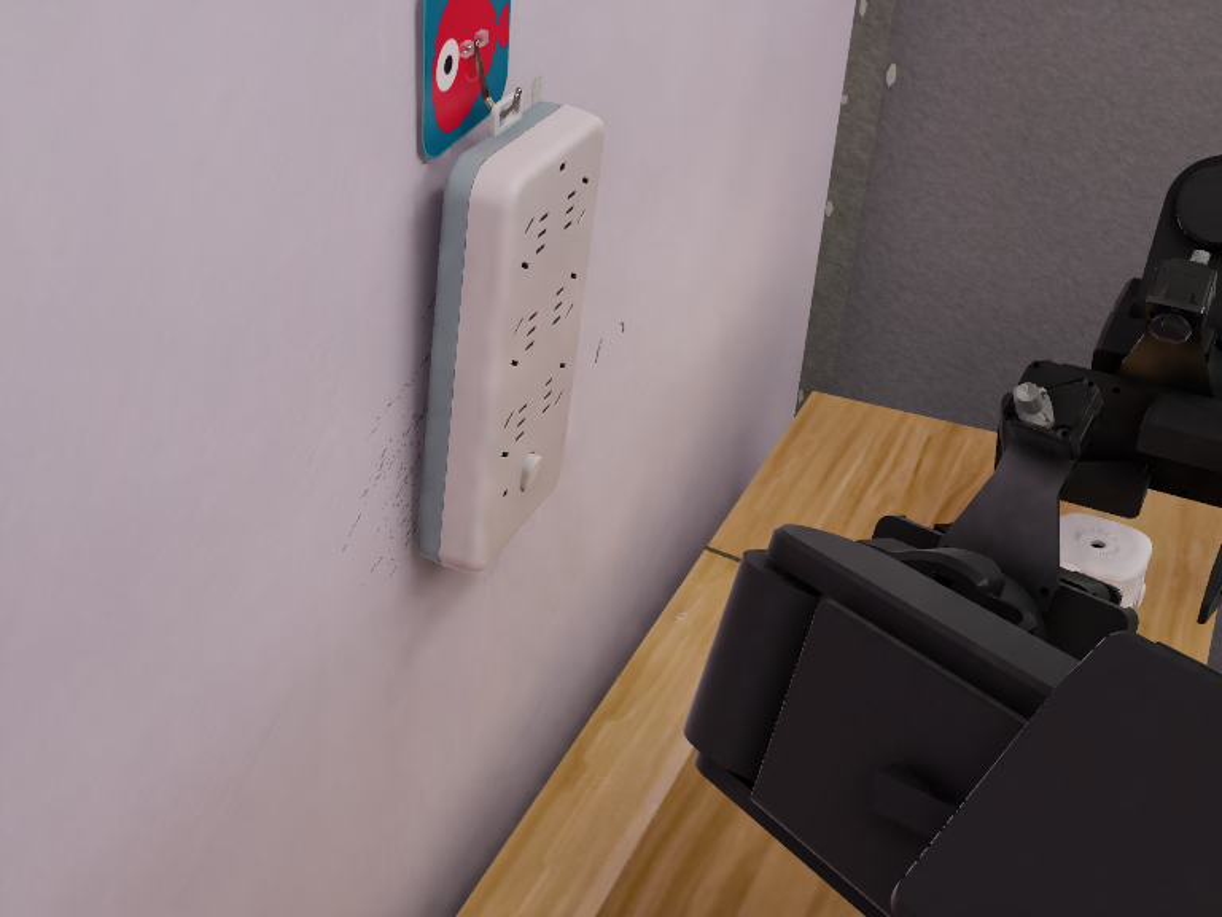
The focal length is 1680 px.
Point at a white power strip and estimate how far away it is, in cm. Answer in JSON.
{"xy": [481, 358], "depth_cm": 62.1}
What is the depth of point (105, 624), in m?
0.475
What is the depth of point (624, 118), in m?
0.810
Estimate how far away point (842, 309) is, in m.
1.402
